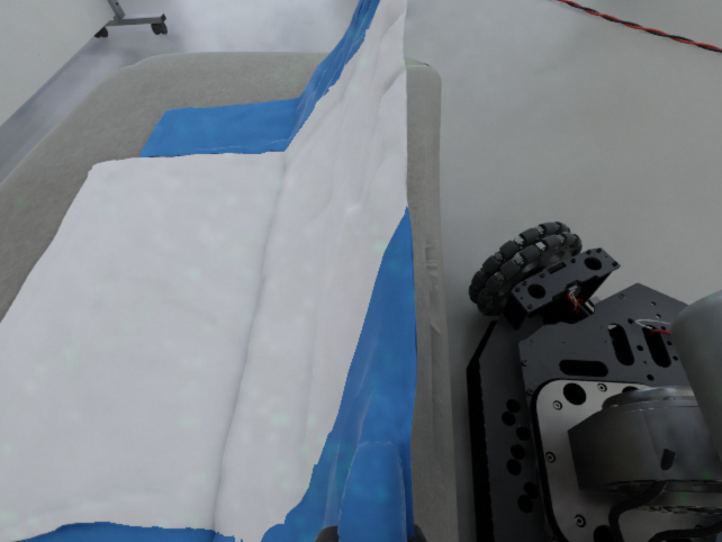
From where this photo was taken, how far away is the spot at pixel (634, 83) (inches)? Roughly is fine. Its depth is about 40 in.
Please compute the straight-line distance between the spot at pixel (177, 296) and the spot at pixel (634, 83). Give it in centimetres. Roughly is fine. Roughly 131 cm in a straight line.
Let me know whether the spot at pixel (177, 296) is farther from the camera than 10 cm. yes
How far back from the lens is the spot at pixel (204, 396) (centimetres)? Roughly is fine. About 24 cm from the camera.
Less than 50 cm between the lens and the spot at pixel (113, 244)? yes
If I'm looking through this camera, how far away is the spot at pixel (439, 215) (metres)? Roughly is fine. Maybe 0.39 m.
